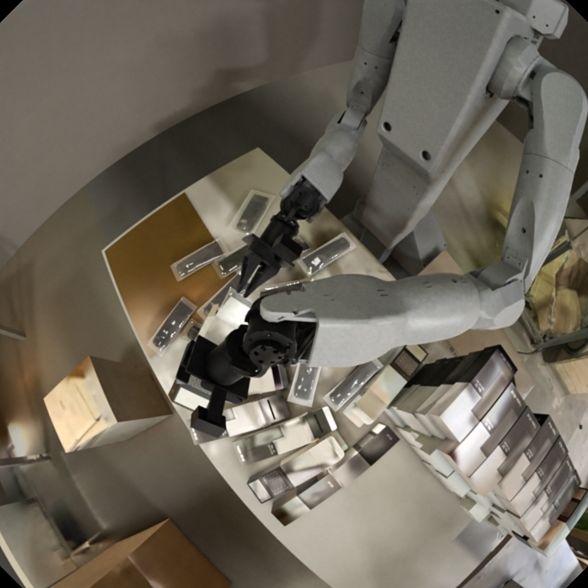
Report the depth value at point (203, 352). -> 38.1 centimeters
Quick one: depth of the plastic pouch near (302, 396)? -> 61.0 centimeters
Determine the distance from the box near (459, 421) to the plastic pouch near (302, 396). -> 35.9 centimeters
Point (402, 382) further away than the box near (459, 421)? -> Yes
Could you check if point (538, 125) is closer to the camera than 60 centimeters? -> Yes
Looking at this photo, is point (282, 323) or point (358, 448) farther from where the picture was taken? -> Point (358, 448)
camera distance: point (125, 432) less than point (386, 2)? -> No
